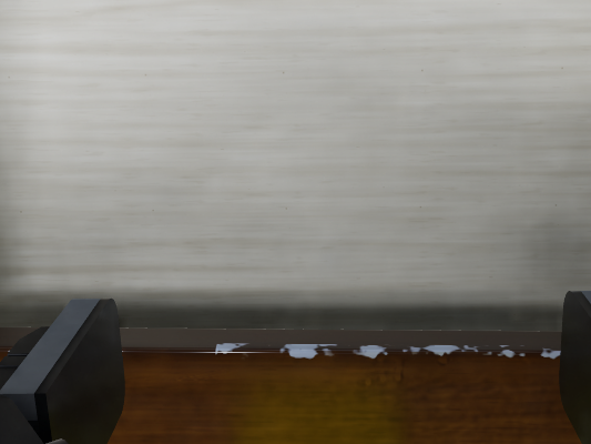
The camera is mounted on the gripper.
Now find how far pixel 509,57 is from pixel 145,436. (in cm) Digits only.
17.2

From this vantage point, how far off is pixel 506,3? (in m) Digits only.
0.287

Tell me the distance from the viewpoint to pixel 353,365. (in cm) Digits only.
22.6

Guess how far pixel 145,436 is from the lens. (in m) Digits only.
0.234

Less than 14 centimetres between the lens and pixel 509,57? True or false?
False

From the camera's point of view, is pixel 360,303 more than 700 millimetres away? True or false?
False

